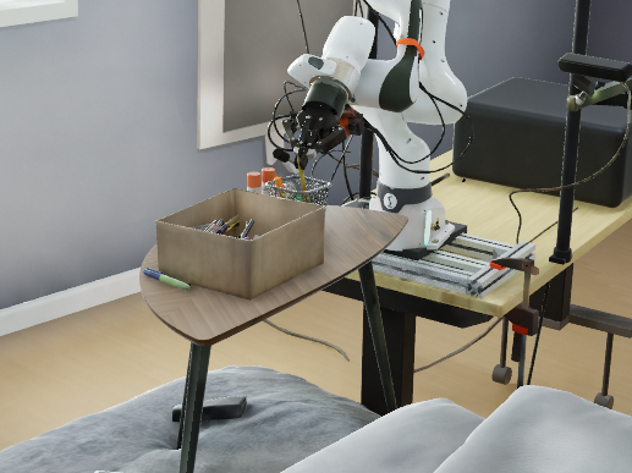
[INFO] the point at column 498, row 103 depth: 3.6 metres
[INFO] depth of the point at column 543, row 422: 2.4 metres
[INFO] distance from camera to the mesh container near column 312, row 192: 2.6 metres
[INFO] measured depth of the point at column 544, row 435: 2.4 metres
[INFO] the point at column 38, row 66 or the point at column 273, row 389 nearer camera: the point at column 273, row 389
